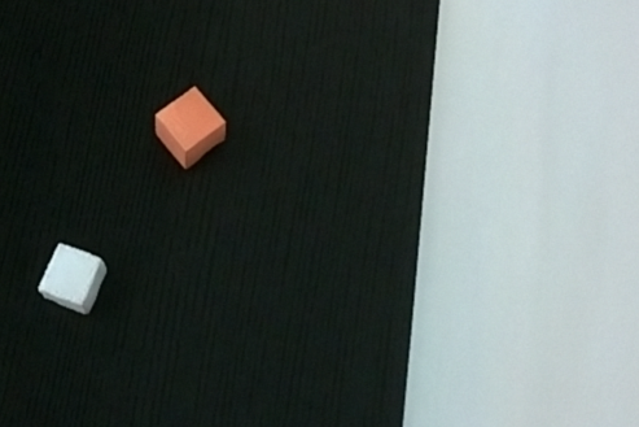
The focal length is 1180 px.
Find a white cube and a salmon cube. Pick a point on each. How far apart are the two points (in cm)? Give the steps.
White cube: pixel (71, 274), depth ≈ 76.2 cm
Salmon cube: pixel (187, 140), depth ≈ 79.5 cm
Gap in the image plane ≈ 11.1 cm
Depth gap = 79.5 - 76.2 = 3.3 cm
Distance = √(gap in the image plane² + depth gap²) = √(11.1² + 3.3²) = 11.6 cm
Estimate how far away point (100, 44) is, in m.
0.860
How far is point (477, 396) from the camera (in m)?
0.558
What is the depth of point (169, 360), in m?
0.768
